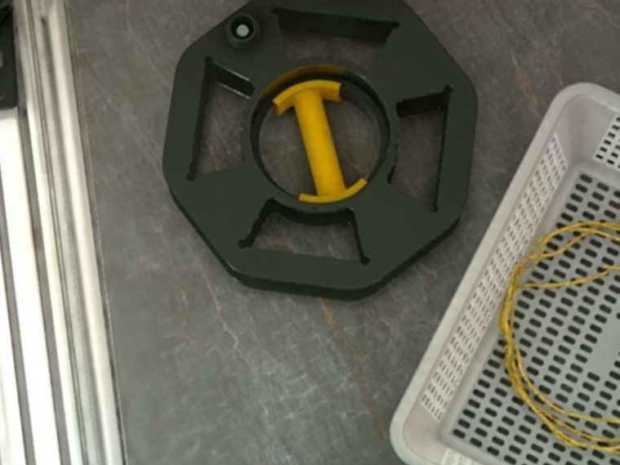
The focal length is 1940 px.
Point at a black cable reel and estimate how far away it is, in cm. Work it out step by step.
Pixel: (230, 207)
Opposite edges: (167, 122), (471, 160)
Size in pixels = sqrt((471 - 167)^2 + (160 - 122)^2) = 306 px
Real size ≈ 25.8 cm
Depth = focal length * real size / size in pixels = 1940 * 25.8 / 306 = 163.6 cm
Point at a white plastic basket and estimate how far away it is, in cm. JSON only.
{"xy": [576, 124], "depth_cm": 164.0}
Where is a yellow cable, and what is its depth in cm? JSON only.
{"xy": [516, 381], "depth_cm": 164.6}
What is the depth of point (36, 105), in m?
1.735
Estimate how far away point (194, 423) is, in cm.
166.8
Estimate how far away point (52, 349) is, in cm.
169.8
